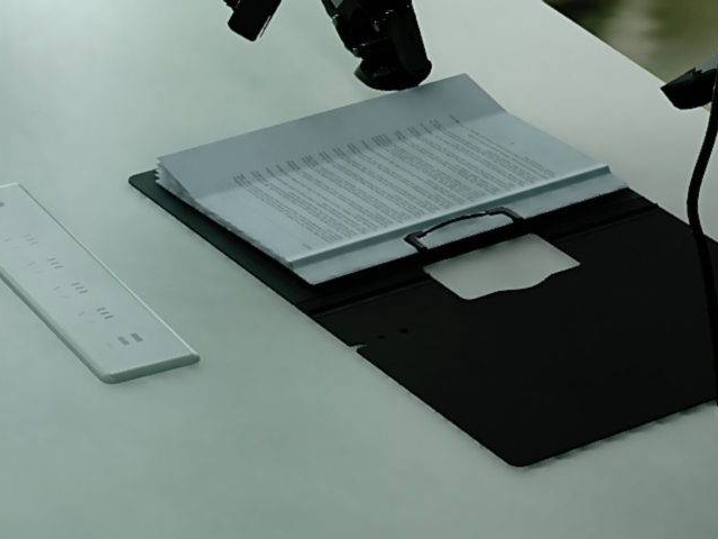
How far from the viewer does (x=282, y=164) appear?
2.50 m

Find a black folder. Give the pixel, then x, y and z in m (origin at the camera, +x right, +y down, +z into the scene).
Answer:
[355, 188], at (-0.003, -0.062, 2.465)

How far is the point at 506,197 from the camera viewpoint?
2.45 m

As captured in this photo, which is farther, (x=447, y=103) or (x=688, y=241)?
(x=447, y=103)

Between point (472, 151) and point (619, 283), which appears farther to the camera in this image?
point (472, 151)

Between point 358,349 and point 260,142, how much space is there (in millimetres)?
300

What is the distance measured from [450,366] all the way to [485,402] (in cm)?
5.3

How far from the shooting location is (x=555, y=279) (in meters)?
2.37

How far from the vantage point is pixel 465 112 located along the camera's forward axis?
8.490 ft

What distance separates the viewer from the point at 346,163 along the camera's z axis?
2505mm

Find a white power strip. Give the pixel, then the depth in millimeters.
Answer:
[63,267], 2354 millimeters

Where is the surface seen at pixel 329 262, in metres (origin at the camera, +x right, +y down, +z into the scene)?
(-0.022, -0.005, 2.360)

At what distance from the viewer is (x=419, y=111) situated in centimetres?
257.9

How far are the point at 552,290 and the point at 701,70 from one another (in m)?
0.31

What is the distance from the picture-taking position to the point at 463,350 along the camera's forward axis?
227.2 centimetres

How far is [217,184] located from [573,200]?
272 mm

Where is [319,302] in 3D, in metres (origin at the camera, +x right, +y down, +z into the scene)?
(-0.029, 0.024, 2.326)

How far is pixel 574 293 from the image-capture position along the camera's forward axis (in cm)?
235.2
